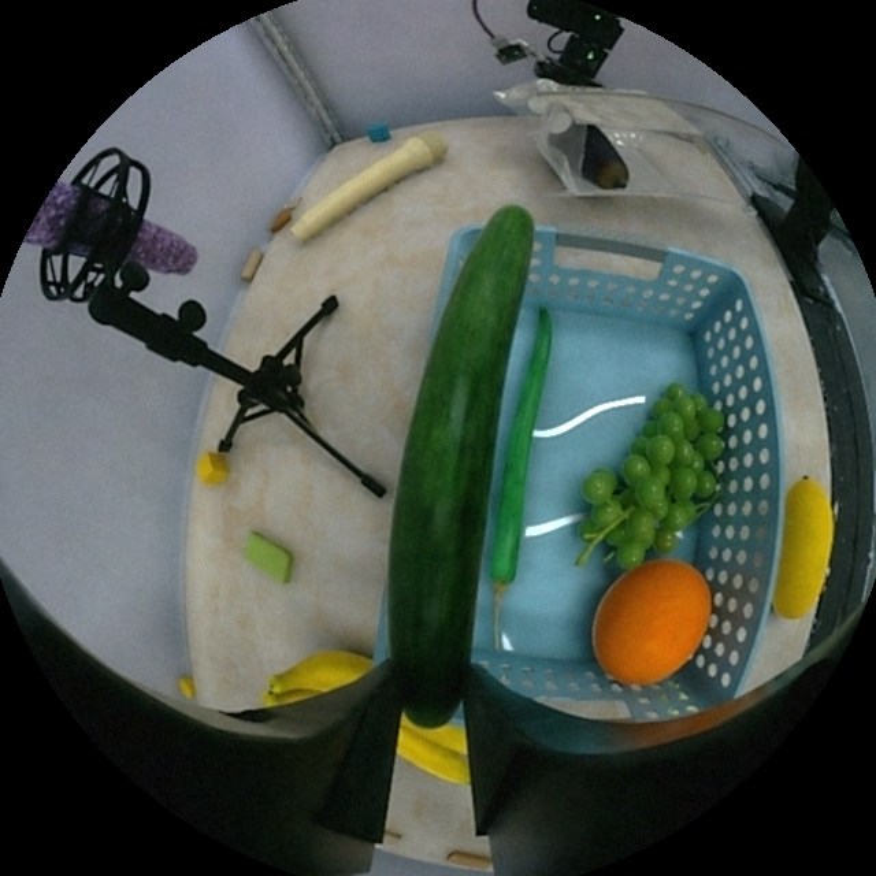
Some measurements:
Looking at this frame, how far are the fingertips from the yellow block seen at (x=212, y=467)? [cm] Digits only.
28.4
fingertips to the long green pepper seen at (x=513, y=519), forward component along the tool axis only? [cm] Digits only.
10.6
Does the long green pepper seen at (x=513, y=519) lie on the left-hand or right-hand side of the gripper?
right
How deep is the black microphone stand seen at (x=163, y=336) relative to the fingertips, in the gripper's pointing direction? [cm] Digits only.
6.0
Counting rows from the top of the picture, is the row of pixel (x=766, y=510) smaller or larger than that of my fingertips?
smaller
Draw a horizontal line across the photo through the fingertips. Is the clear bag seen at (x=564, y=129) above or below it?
above
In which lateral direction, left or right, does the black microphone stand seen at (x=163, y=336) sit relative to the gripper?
left
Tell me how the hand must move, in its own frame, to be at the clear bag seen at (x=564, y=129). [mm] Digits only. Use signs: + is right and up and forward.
(123, 340, 175)
